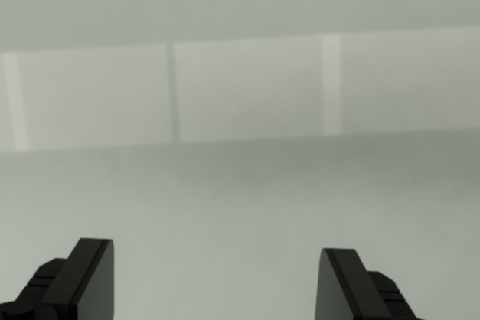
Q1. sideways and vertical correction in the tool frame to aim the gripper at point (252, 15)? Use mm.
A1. right by 10 mm / up by 56 mm

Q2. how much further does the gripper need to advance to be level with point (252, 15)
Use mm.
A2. 72 mm

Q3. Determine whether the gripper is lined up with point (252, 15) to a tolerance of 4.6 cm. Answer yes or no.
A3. no

